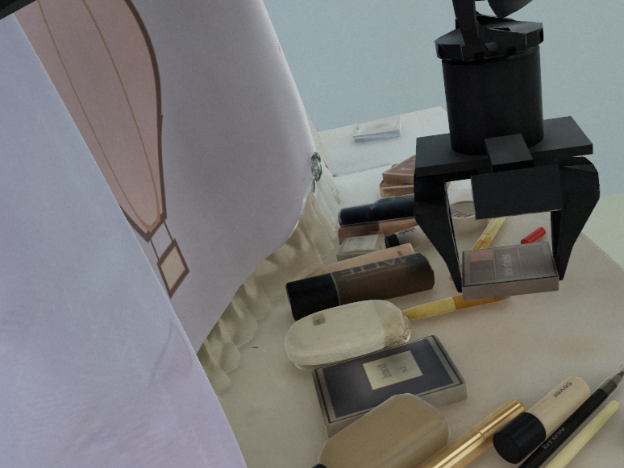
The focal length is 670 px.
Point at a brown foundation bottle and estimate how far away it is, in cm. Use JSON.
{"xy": [405, 275], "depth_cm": 56.6}
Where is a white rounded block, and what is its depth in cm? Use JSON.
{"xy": [331, 333], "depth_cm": 48.8}
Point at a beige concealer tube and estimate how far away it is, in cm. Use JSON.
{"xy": [509, 441], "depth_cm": 37.4}
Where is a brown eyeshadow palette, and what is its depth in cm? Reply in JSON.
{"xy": [497, 279], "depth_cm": 44.5}
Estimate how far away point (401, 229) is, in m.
0.68
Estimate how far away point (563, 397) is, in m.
0.40
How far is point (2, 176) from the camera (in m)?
0.21
